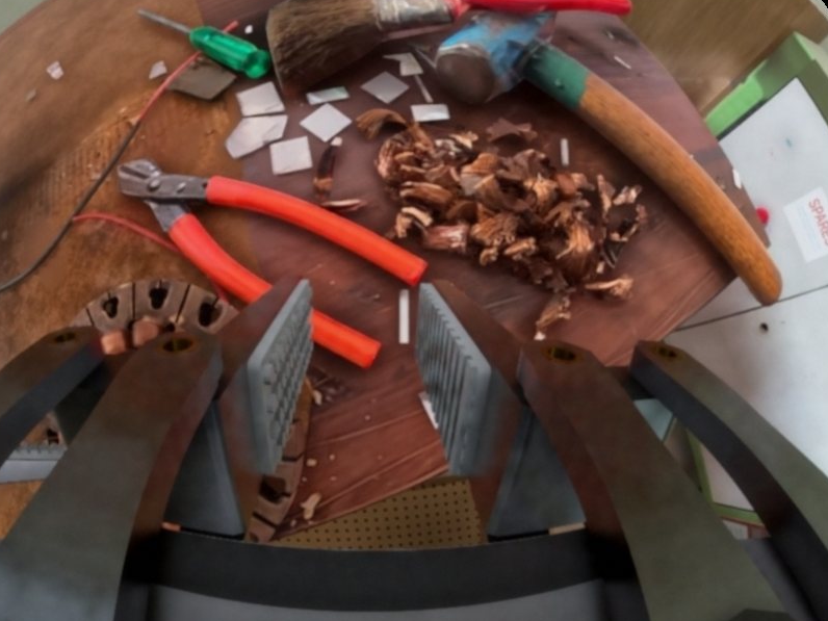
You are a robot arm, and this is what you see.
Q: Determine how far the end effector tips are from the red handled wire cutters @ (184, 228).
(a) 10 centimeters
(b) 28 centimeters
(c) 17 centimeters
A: a
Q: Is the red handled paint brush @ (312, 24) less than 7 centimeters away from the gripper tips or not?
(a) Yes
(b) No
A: b
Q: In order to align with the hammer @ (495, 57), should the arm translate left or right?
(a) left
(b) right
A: b
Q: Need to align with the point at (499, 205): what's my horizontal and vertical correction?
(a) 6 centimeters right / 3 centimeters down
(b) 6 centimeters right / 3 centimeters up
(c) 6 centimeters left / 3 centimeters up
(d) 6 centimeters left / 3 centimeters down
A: b
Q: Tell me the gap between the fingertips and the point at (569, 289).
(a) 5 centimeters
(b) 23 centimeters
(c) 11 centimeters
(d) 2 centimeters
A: c
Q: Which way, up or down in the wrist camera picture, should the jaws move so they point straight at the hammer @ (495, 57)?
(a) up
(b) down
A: a
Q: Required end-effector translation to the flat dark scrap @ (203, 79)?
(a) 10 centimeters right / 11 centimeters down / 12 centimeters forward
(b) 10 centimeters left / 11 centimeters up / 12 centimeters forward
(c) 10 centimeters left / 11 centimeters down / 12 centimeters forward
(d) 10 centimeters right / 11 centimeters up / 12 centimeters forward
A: b
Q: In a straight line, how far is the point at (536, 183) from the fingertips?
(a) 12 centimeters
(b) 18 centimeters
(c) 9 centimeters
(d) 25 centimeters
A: a
